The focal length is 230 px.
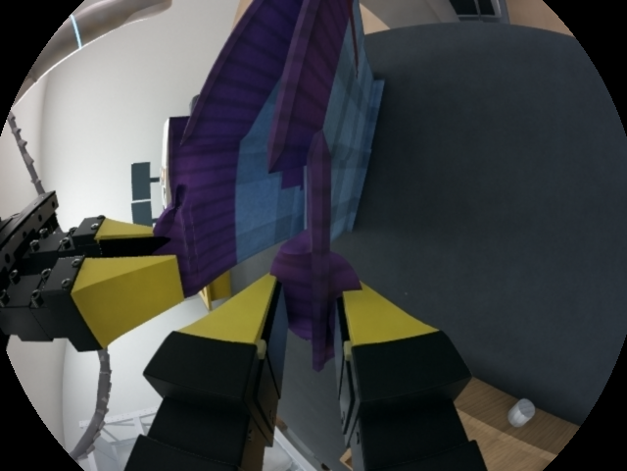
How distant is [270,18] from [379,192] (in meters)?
0.152

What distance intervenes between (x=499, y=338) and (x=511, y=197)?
0.317 ft

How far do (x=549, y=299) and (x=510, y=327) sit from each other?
0.110ft

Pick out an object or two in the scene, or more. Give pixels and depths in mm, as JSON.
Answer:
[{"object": "checkered cloth", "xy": [303, 157], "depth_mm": 64}]

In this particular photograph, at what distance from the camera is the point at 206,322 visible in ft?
0.142

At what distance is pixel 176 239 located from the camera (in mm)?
81

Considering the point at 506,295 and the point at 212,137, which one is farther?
the point at 506,295

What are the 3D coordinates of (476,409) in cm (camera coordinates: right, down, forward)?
(11.2, 12.0, 9.3)

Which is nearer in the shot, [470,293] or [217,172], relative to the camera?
[217,172]

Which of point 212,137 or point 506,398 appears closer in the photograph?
point 212,137

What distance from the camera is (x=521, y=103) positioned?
0.080 meters

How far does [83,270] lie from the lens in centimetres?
4.5

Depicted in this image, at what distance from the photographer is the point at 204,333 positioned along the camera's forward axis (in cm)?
3.9

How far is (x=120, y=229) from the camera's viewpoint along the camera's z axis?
0.071 meters

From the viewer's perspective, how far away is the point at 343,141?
0.114m

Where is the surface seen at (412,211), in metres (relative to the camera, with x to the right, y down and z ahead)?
(0.074, -0.018, 0.157)

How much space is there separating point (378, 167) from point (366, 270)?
9.0 cm

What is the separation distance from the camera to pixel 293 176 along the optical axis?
12.6 centimetres
